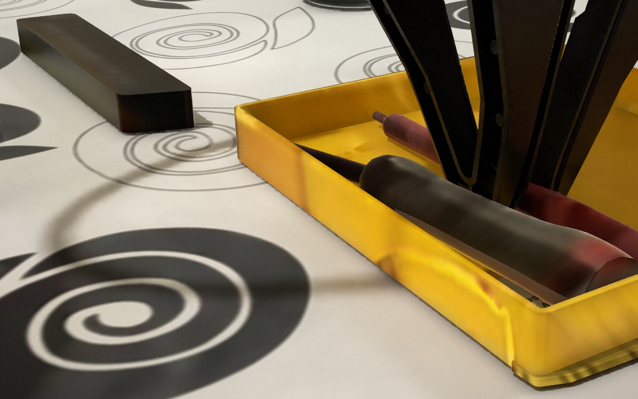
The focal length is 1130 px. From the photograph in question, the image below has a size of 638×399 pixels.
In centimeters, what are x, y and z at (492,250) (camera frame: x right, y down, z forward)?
(3.3, 1.0, 21.5)

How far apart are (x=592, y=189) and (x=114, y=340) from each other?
116 millimetres

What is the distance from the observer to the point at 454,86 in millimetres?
245

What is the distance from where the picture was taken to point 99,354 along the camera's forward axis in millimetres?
206

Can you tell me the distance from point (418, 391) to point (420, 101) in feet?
0.262

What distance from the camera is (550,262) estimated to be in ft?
0.664

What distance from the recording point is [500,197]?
23.6cm

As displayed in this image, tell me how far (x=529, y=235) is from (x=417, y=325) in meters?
0.027

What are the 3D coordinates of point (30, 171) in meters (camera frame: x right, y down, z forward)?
(-0.074, -0.007, 0.290)

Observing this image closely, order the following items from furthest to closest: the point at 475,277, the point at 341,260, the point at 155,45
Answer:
the point at 155,45
the point at 341,260
the point at 475,277

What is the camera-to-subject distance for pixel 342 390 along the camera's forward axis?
7.57 inches

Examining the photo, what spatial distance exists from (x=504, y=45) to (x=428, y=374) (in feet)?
0.200

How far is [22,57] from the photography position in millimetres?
386

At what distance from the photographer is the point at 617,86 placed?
0.231 m

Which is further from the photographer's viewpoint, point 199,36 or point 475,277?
point 199,36

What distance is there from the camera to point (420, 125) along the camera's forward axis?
283mm

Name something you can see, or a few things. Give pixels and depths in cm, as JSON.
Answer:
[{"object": "black case", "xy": [109, 81], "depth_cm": 31.9}]

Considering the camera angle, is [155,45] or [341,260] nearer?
[341,260]
